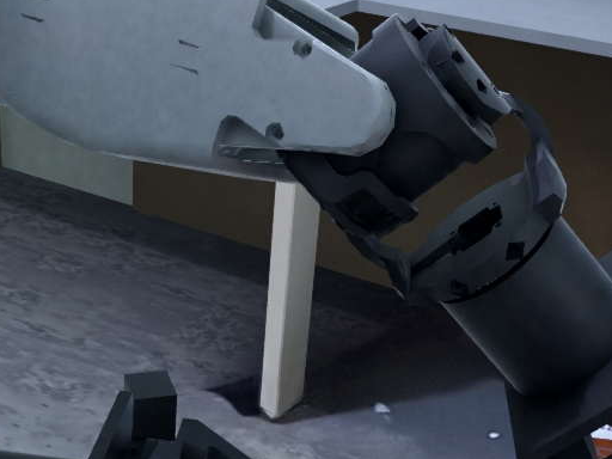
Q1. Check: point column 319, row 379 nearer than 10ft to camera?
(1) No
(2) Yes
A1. (2) Yes

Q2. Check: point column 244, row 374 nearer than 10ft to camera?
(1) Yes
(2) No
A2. (1) Yes

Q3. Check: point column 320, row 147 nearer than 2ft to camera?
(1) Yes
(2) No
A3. (1) Yes

